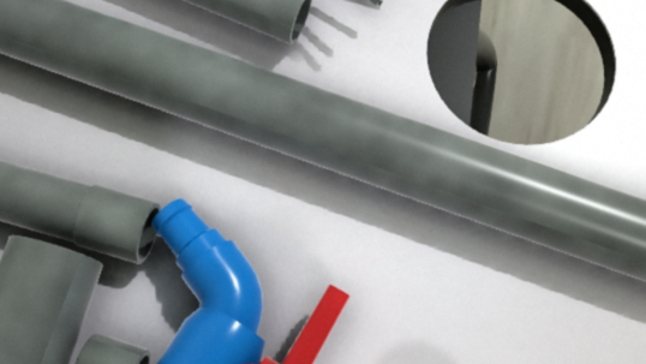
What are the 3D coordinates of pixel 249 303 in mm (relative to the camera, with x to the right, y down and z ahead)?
(-24, 39, 235)

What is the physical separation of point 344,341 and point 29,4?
0.164m

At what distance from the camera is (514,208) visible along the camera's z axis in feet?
0.812

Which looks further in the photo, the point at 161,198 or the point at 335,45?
the point at 335,45

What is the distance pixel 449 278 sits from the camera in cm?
26.3

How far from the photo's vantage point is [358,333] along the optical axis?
25.6 centimetres

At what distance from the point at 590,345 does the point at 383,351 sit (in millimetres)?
73

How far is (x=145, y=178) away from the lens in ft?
0.889

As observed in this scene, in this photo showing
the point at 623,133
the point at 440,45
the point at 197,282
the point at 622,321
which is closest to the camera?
the point at 197,282

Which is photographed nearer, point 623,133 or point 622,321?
point 622,321

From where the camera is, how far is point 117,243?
244mm

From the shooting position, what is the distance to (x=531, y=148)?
27.9 centimetres

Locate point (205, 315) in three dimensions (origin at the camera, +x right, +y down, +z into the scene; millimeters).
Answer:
(-37, 43, 232)

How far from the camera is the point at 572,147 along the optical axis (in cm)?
28.0

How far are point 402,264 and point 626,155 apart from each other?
0.313ft

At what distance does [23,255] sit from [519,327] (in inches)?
6.69

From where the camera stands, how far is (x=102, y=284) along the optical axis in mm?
259

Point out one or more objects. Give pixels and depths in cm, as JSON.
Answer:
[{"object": "thin gray pipe", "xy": [124, 226], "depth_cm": 24.2}]
